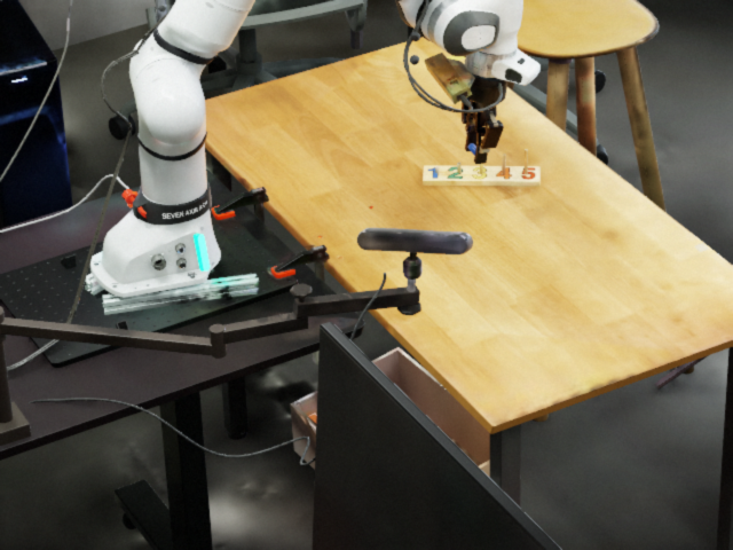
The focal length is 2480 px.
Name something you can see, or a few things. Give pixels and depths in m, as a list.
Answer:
- wooden peg board [441,174]: 4.565 m

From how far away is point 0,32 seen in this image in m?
5.811

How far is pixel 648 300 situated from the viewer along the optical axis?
4225mm

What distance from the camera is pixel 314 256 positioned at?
14.112 ft

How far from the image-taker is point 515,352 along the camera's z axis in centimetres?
411.0

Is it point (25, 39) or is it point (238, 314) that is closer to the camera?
point (238, 314)

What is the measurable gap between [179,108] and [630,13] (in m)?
1.368

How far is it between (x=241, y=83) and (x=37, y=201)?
622 mm

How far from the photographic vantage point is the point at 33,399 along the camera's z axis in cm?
403.5

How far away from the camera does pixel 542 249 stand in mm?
4369

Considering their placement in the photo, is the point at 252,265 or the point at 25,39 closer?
the point at 252,265

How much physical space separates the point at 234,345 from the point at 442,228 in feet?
1.646

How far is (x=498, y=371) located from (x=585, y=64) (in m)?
1.323

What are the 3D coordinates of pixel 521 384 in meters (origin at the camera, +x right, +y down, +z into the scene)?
(0.253, 0.178, 4.035)

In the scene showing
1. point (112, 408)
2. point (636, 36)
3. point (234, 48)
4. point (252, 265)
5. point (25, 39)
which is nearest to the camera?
point (112, 408)

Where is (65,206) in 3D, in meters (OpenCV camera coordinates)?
(-0.717, -0.163, 5.909)

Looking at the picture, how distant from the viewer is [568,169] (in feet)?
15.067

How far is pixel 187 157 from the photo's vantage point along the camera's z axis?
411.3 cm
